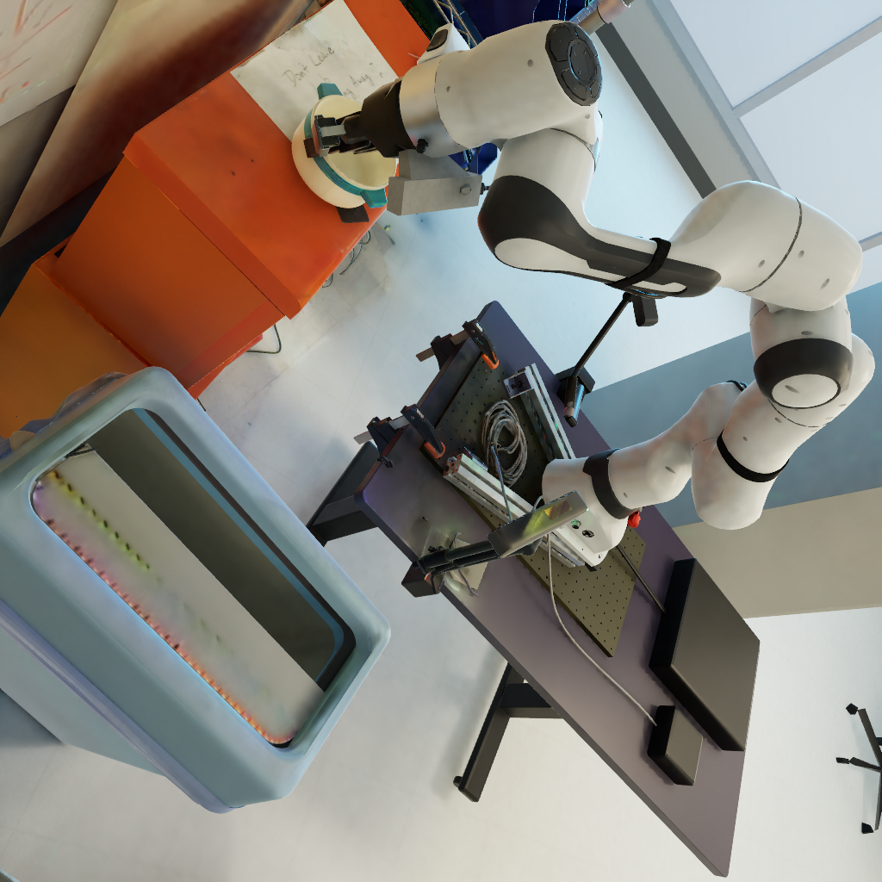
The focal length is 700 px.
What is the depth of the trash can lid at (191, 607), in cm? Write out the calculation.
Real size ≈ 48.1 cm
Edges: (38, 432), (318, 751)
Apparent size = √((318 - 38)² + (751 - 432)²) = 424 px
Distance from the camera = focal length · real size / apparent size = 700 · 48.1 / 424 = 79.4 cm
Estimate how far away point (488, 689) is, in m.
2.193
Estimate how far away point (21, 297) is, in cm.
104.2
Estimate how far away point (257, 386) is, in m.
1.921
